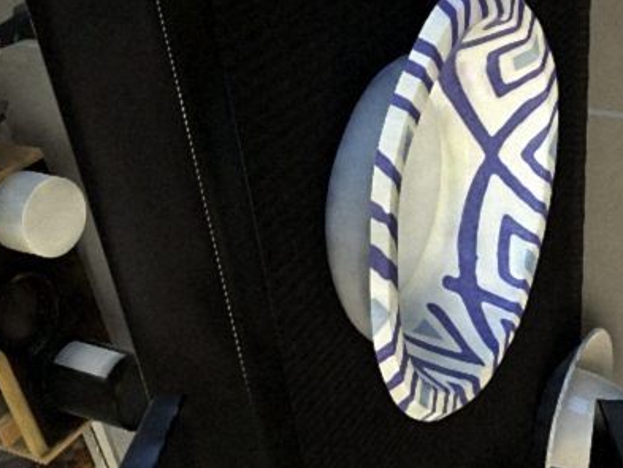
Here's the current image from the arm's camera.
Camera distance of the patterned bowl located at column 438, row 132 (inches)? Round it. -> 15
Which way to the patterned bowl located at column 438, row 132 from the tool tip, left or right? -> right
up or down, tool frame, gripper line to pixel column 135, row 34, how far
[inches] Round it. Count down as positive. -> -3
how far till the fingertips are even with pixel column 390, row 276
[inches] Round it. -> 3
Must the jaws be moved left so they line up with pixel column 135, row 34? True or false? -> True
